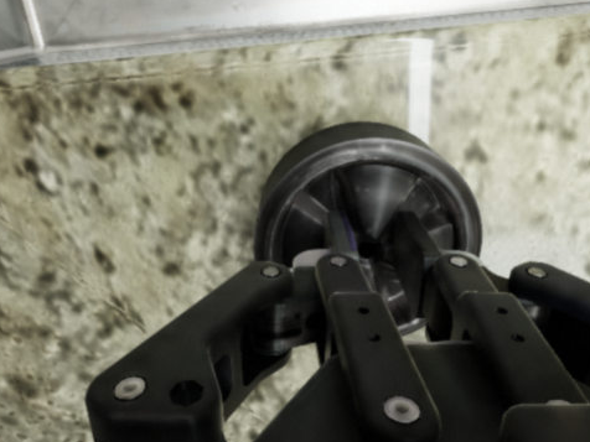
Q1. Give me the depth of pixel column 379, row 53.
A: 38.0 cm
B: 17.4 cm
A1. B

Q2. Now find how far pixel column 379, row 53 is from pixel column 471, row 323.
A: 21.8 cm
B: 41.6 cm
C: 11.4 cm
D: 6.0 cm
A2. C

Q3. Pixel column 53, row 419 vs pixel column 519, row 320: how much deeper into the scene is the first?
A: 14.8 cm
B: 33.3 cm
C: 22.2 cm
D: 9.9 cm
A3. A

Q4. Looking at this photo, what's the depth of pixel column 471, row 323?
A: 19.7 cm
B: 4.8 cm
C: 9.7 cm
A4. C

